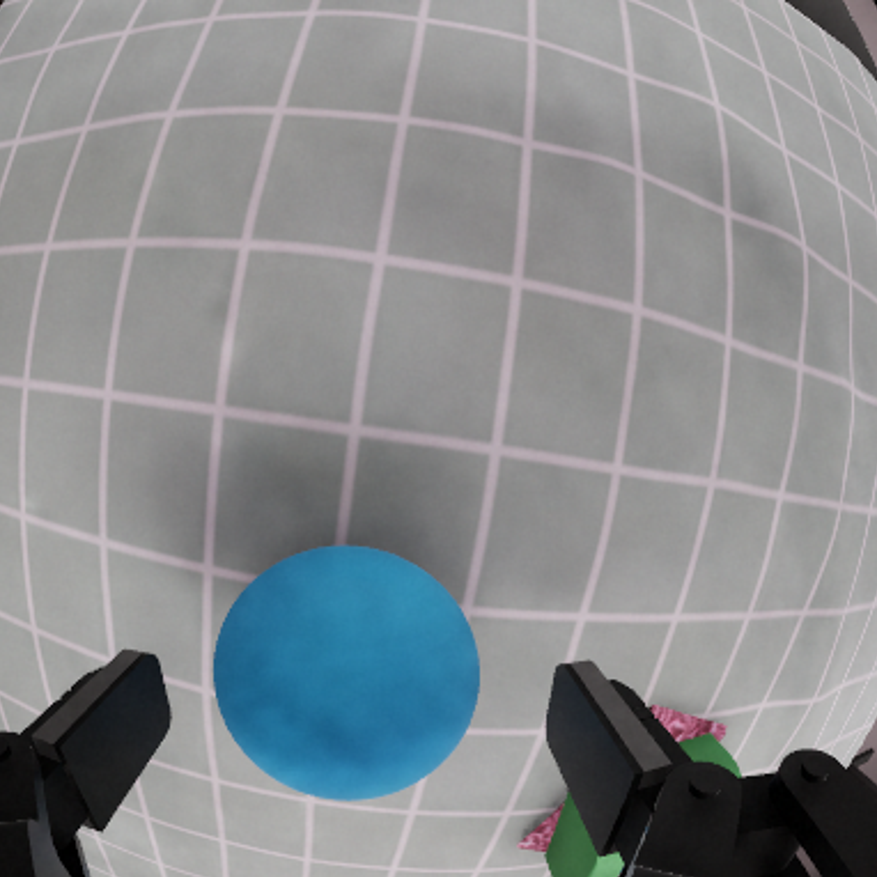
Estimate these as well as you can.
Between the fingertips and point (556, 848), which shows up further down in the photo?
point (556, 848)
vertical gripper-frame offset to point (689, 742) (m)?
down: 0.067 m
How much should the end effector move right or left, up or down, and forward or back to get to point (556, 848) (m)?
right: 0.076 m, then down: 0.113 m, then forward: 0.027 m
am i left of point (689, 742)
yes
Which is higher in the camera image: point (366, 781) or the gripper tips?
the gripper tips
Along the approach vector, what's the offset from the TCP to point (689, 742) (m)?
0.031 m
